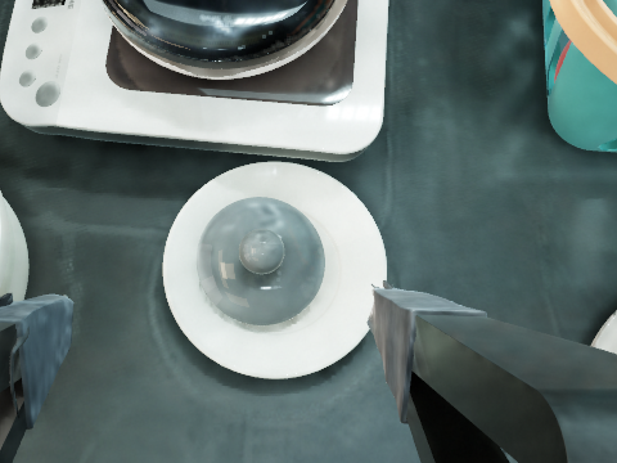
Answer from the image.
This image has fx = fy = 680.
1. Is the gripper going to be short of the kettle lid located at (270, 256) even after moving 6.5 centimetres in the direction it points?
Yes
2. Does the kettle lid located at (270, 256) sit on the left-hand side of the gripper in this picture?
No
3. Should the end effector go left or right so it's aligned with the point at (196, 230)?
Left
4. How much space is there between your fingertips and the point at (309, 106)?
~171 millimetres
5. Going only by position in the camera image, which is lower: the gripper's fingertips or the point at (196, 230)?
The gripper's fingertips
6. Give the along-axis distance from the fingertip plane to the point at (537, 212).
~163 millimetres
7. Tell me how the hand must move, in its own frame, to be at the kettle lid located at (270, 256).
Right: 15 millimetres, down: 58 millimetres and forward: 121 millimetres
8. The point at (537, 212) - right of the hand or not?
Yes
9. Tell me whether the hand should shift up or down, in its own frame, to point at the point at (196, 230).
Down
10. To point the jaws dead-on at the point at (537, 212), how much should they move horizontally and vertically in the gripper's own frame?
Right: 143 millimetres and down: 58 millimetres
